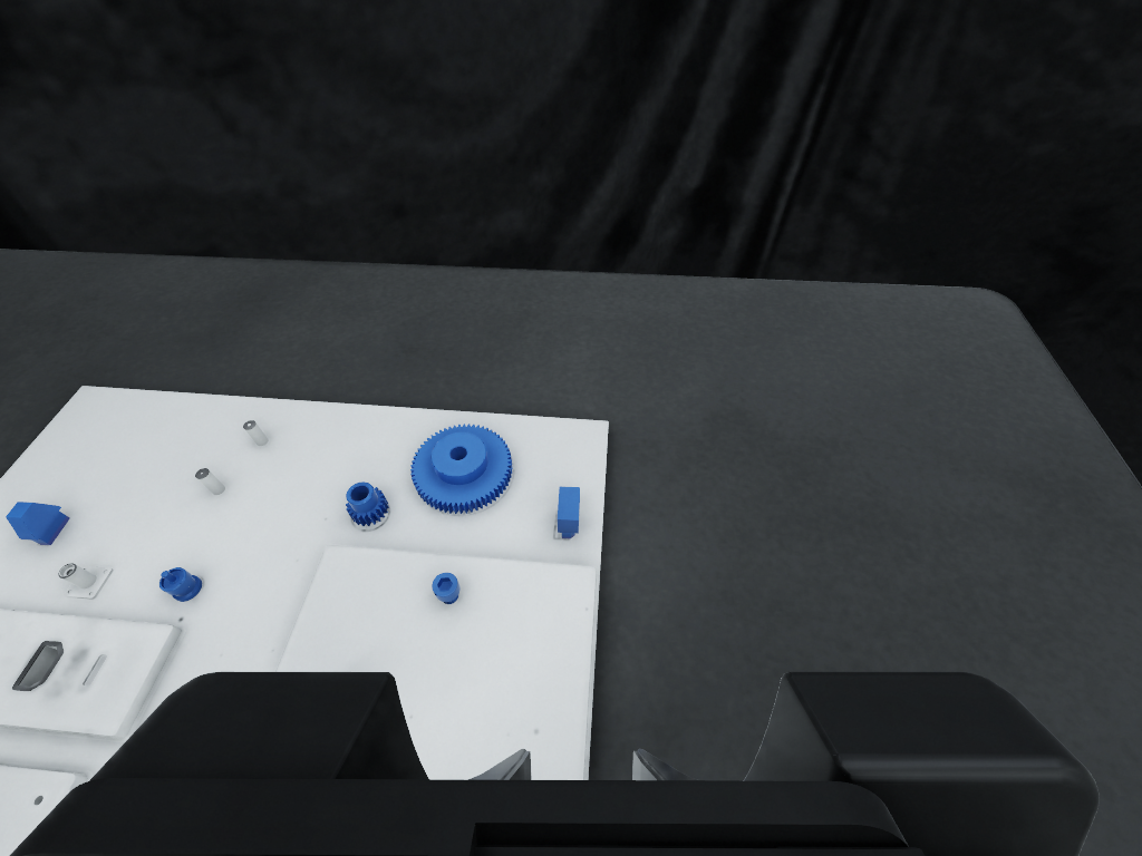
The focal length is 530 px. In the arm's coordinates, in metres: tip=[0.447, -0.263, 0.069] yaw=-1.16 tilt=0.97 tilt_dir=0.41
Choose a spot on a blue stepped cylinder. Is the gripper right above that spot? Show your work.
Blue stepped cylinder: pixel (181, 585)
Where the gripper would land: (578, 792)
Gap right in the picture ≈ -0.210 m
Gap up in the picture ≈ 0.089 m
Picture right, in the arm's axes = (cos(yaw), sin(yaw)) = (cos(-1.16), sin(-1.16)) = (0.399, -0.917)
Picture up, in the arm's axes = (-sin(yaw), cos(yaw)) = (0.917, 0.399)
Move = gap right · picture right + gap up · picture up = -0.210 · (0.399, -0.917) + 0.089 · (0.917, 0.399) = (-0.002, 0.228) m
New position = tip + move = (0.447, -0.263) + (-0.002, 0.228) = (0.445, -0.035) m
Length of the move = √((-0.002)² + 0.228²) = 0.228 m
Lined up (within 0.02 m)? 0.228 ≥ 0.02, so no
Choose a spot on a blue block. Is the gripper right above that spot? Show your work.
Blue block: pixel (30, 517)
Where the gripper would land: (578, 792)
Gap right in the picture ≈ -0.306 m
Gap up in the picture ≈ 0.124 m
Picture right, in the arm's axes = (cos(yaw), sin(yaw)) = (cos(-1.16), sin(-1.16)) = (0.399, -0.917)
Picture up, in the arm's axes = (-sin(yaw), cos(yaw)) = (0.917, 0.399)
Move = gap right · picture right + gap up · picture up = -0.306 · (0.399, -0.917) + 0.124 · (0.917, 0.399) = (-0.008, 0.330) m
New position = tip + move = (0.447, -0.263) + (-0.008, 0.330) = (0.439, 0.067) m
Length of the move = √((-0.008)² + 0.330²) = 0.330 m
Lined up (within 0.02 m)? 0.330 ≥ 0.02, so no
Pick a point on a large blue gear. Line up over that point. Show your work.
Large blue gear: pixel (467, 457)
Where the gripper would land: (578, 792)
Gap right in the picture ≈ -0.067 m
Gap up in the picture ≈ 0.168 m
Picture right, in the arm's axes = (cos(yaw), sin(yaw)) = (cos(-1.16), sin(-1.16)) = (0.399, -0.917)
Picture up, in the arm's axes = (-sin(yaw), cos(yaw)) = (0.917, 0.399)
Move = gap right · picture right + gap up · picture up = -0.067 · (0.399, -0.917) + 0.168 · (0.917, 0.399) = (0.127, 0.128) m
New position = tip + move = (0.447, -0.263) + (0.127, 0.128) = (0.574, -0.135) m
Length of the move = √(0.127² + 0.128²) = 0.180 m
Already lined up (within 0.02 m)? 0.180 ≥ 0.02, so no
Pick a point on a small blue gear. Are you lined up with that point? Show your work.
Small blue gear: pixel (367, 511)
Where the gripper would land: (578, 792)
Gap right in the picture ≈ -0.123 m
Gap up in the picture ≈ 0.135 m
Picture right, in the arm's axes = (cos(yaw), sin(yaw)) = (cos(-1.16), sin(-1.16)) = (0.399, -0.917)
Picture up, in the arm's axes = (-sin(yaw), cos(yaw)) = (0.917, 0.399)
Move = gap right · picture right + gap up · picture up = -0.123 · (0.399, -0.917) + 0.135 · (0.917, 0.399) = (0.075, 0.167) m
New position = tip + move = (0.447, -0.263) + (0.075, 0.167) = (0.522, -0.096) m
Length of the move = √(0.075² + 0.167²) = 0.183 m
Lined up (within 0.02 m)? 0.183 ≥ 0.02, so no
